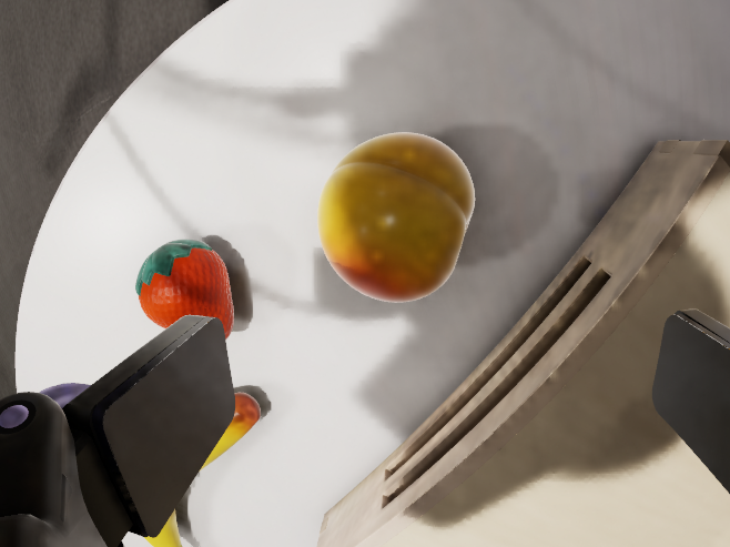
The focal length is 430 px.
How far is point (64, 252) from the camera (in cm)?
19.5
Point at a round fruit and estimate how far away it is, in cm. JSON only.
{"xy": [399, 205], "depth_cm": 12.7}
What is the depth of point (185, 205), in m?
0.189
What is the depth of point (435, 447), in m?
0.176
